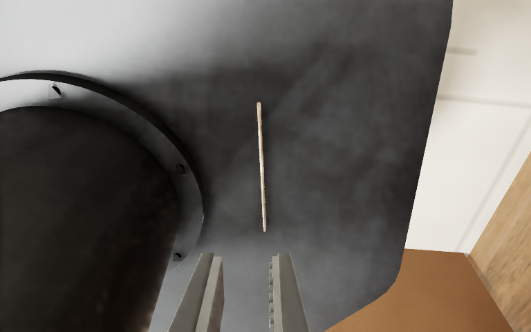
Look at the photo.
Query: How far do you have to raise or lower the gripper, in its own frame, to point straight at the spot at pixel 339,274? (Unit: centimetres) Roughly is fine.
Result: down 12 centimetres
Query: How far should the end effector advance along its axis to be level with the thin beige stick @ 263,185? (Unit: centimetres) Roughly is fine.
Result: 14 centimetres
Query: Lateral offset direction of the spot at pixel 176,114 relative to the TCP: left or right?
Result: left
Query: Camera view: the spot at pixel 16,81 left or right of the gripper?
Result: left
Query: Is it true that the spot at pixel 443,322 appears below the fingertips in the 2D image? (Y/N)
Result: Y
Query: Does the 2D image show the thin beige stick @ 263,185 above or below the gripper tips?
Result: above
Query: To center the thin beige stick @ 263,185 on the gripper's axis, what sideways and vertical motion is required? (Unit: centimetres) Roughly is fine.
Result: right 1 centimetre / down 2 centimetres
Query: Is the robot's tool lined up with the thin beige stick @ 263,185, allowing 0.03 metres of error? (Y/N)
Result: Y
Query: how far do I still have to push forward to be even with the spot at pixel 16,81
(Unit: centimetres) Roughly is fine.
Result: 11 centimetres
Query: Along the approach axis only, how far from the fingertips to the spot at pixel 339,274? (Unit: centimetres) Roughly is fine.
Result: 17 centimetres
